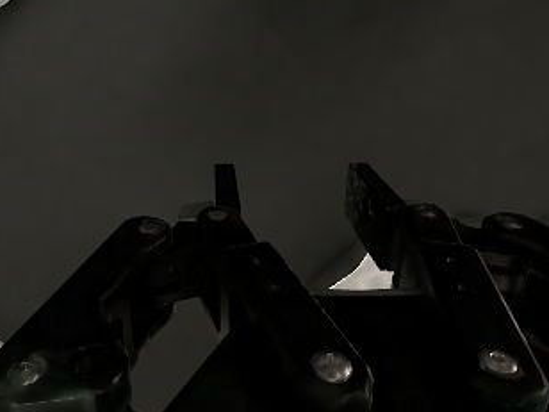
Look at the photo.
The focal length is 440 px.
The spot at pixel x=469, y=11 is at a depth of 27.2 cm.
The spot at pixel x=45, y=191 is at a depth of 28.0 cm.
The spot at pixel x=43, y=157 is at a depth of 26.8 cm.
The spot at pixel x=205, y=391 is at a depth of 7.6 cm.
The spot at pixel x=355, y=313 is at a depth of 9.5 cm.
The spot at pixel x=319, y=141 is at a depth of 29.7 cm.
